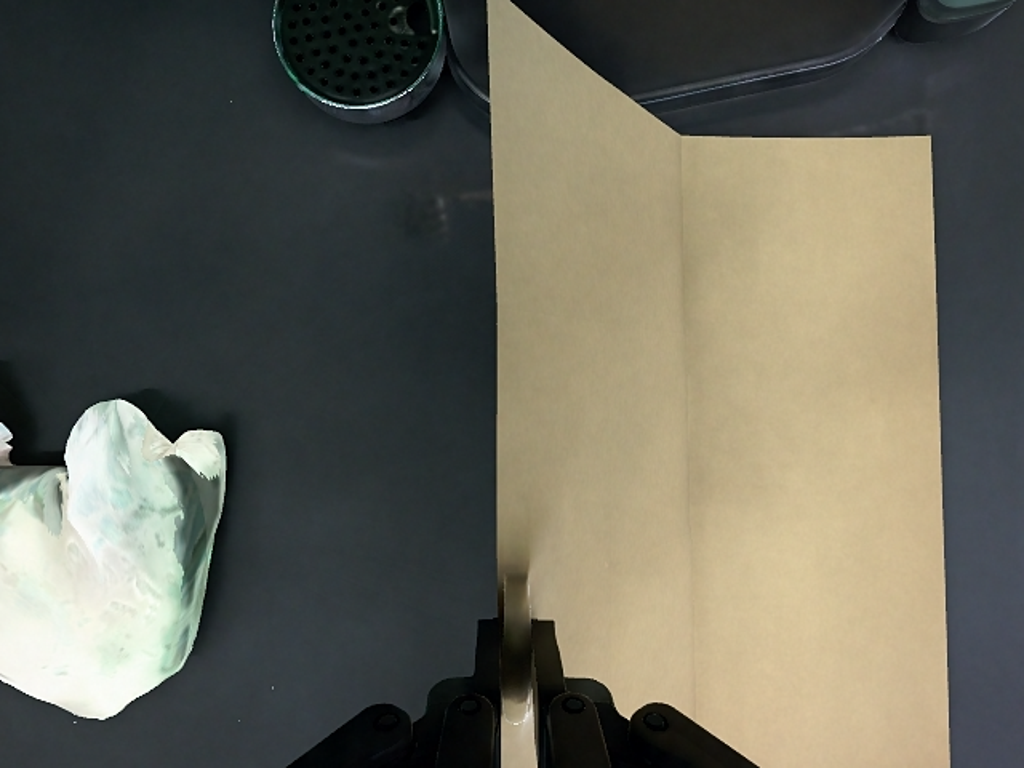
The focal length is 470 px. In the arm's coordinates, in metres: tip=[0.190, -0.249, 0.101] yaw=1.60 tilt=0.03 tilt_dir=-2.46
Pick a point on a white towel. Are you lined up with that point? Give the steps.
White towel: pixel (111, 527)
Going straight down, the gripper lands at: (518, 534)
Offset right in the image ≈ -0.220 m
Offset up in the image ≈ 0.012 m
Image right, in the arm's axes = (cos(yaw), sin(yaw)) = (cos(1.60), sin(1.60)) = (-0.029, 1.000)
Image up, in the arm's axes = (-sin(yaw), cos(yaw)) = (-1.000, -0.029)
Move = offset right × image right + offset up × image up = -0.220 × (-0.029, 1.000) + 0.012 × (-1.000, -0.029) = (-0.006, -0.220) m
New position = tip + move = (0.190, -0.249) + (-0.006, -0.220) = (0.184, -0.469) m
Distance to move = √((-0.006)² + (-0.220)²) = 0.220 m
Lined up (within 0.02 m)? 0.220 ≥ 0.02, so no
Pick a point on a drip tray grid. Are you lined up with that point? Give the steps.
Drip tray grid: pixel (346, 50)
Going straight down, the gripper lands at: (518, 534)
Offset right in the image ≈ -0.090 m
Offset up in the image ≈ 0.265 m
Image right, in the arm's axes = (cos(yaw), sin(yaw)) = (cos(1.60), sin(1.60)) = (-0.029, 1.000)
Image up, in the arm's axes = (-sin(yaw), cos(yaw)) = (-1.000, -0.029)
Move = offset right × image right + offset up × image up = -0.090 × (-0.029, 1.000) + 0.265 × (-1.000, -0.029) = (-0.262, -0.098) m
New position = tip + move = (0.190, -0.249) + (-0.262, -0.098) = (-0.072, -0.347) m
Distance to move = √((-0.262)² + (-0.098)²) = 0.280 m
Lined up (within 0.02 m)? 0.280 ≥ 0.02, so no
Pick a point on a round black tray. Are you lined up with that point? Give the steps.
Round black tray: pixel (346, 112)
Going straight down, the gripper lands at: (518, 534)
Offset right in the image ≈ -0.090 m
Offset up in the image ≈ 0.233 m
Image right, in the arm's axes = (cos(yaw), sin(yaw)) = (cos(1.60), sin(1.60)) = (-0.029, 1.000)
Image up, in the arm's axes = (-sin(yaw), cos(yaw)) = (-1.000, -0.029)
Move = offset right × image right + offset up × image up = -0.090 × (-0.029, 1.000) + 0.233 × (-1.000, -0.029) = (-0.230, -0.097) m
New position = tip + move = (0.190, -0.249) + (-0.230, -0.097) = (-0.040, -0.346) m
Distance to move = √((-0.230)² + (-0.097)²) = 0.250 m
Lined up (within 0.02 m)? 0.250 ≥ 0.02, so no
